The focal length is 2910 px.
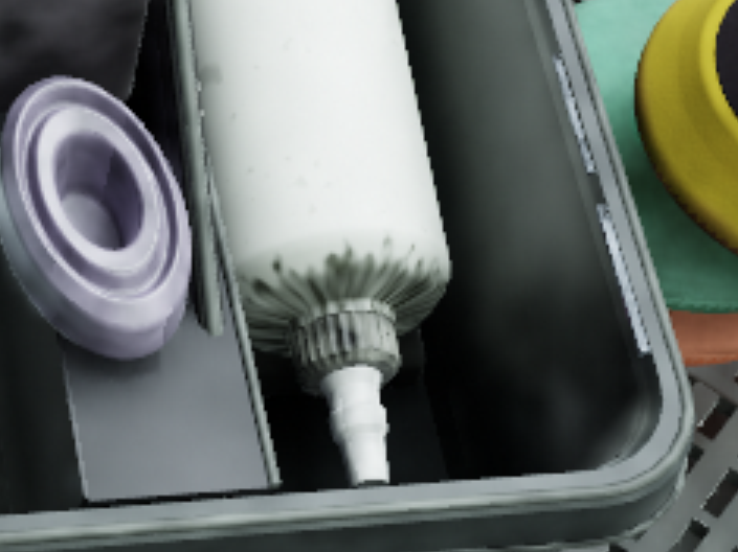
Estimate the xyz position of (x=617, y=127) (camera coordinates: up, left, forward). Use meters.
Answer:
(0.039, -0.064, 0.758)

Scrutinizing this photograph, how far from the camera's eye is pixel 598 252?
66.8 cm

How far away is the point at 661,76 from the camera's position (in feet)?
2.37

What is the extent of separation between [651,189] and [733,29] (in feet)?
0.17

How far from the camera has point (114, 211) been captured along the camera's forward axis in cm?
62.3

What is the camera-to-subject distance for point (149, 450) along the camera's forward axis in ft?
1.98

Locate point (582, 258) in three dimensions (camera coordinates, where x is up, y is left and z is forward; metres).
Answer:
(0.004, -0.049, 0.676)

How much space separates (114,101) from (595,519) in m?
0.14

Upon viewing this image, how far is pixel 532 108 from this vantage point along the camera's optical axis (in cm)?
70.3

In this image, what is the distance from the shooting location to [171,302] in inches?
23.75

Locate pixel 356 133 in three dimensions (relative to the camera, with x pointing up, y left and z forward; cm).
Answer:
(3.5, 0.3, 71.1)

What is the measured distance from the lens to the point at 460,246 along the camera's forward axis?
747mm

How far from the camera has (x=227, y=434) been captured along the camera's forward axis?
0.61 meters

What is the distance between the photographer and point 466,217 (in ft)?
2.44
